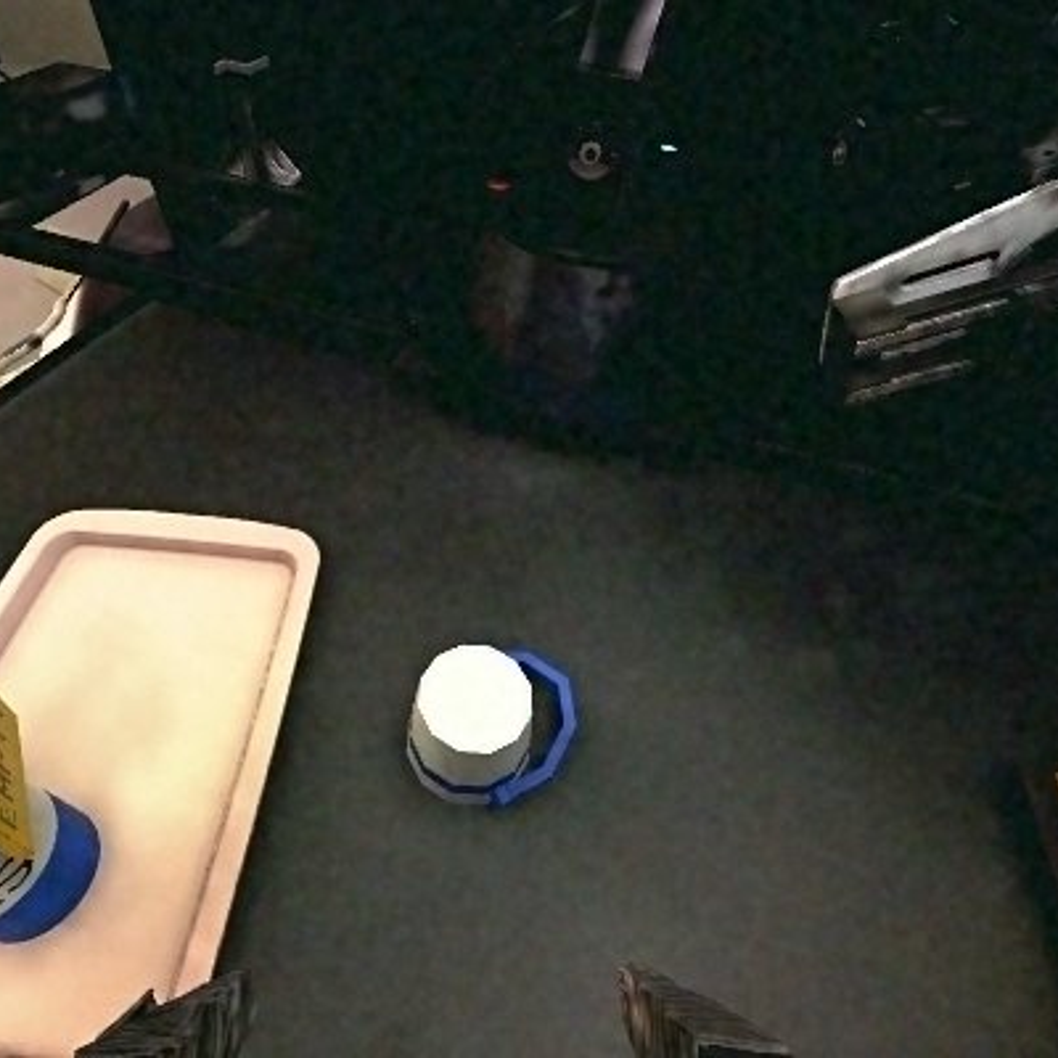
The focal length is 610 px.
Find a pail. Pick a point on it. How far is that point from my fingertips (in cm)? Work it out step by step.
Where the fingertips would meet: pixel (436, 976), depth ≈ 10.7 cm
Pail: pixel (480, 683), depth ≈ 22.5 cm
Ahead = object depth - fingertip depth = 22.5 - 10.7 = 11.8 cm
Right of the fingertips ≈ 1.5 cm
Down from the fingertips ≈ -2.1 cm
Straight-line distance = √(ahead² + right² + down²) = √(11.8² + 1.5² + (-2.1)²) = 12.1 cm
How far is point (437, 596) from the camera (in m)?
0.303
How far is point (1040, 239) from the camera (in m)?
0.196
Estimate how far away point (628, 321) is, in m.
0.345
